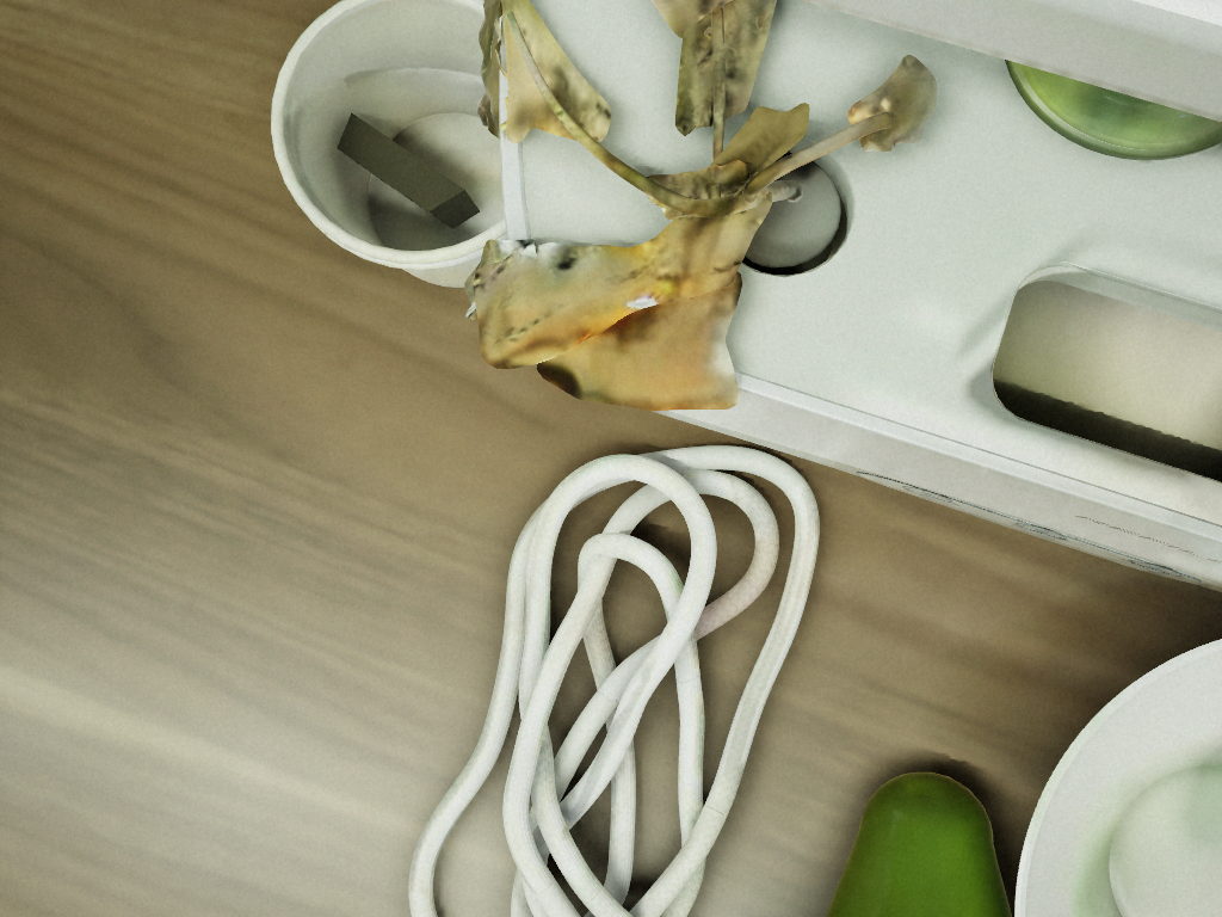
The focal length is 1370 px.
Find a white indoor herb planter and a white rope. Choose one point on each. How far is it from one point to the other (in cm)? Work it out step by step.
White indoor herb planter: pixel (980, 475), depth: about 22.1 cm
White rope: pixel (528, 620), depth: about 33.9 cm
Gap across the image: about 8.8 cm
Depth gap = 33.9 - 22.1 = 11.8 cm
Straight-line distance = sqrt(gap across the image^2 + depth gap^2) = sqrt(8.8^2 + 11.8^2) = 14.7 cm
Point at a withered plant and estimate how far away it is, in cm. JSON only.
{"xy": [592, 301], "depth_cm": 20.0}
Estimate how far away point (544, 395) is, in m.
0.353
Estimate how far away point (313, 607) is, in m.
0.352
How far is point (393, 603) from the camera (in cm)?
35.1
